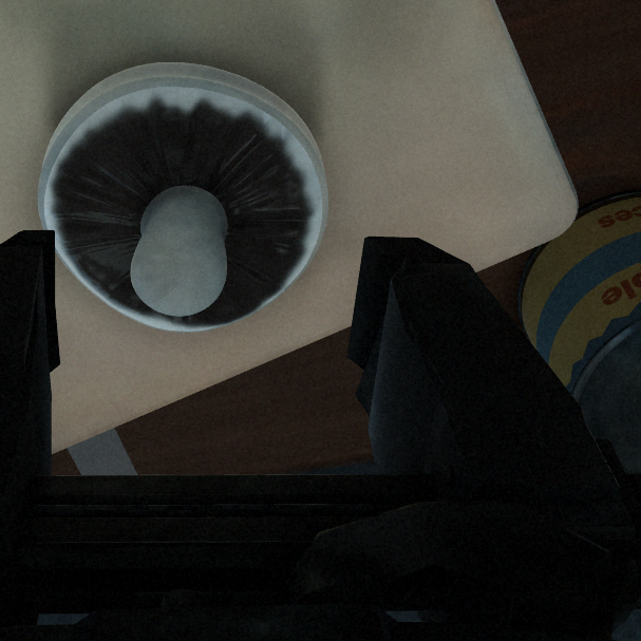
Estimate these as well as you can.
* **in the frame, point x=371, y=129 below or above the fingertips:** above
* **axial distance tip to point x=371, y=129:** 4.2 cm
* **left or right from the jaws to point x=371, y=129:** right
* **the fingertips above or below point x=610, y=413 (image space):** above
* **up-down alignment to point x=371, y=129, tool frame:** 0.5 cm up
